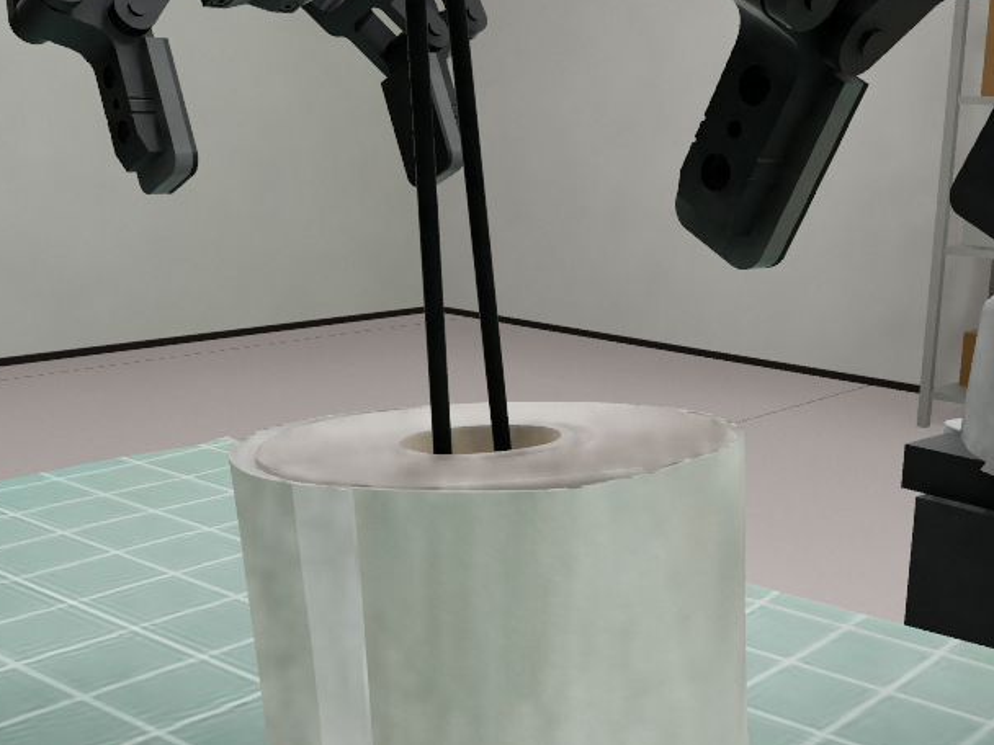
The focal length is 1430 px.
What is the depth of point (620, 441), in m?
0.350
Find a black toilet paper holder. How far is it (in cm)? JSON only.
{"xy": [420, 28], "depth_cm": 32.5}
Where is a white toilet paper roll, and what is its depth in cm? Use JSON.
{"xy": [563, 593], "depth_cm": 30.3}
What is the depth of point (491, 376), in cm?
36.3
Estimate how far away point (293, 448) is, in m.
0.357
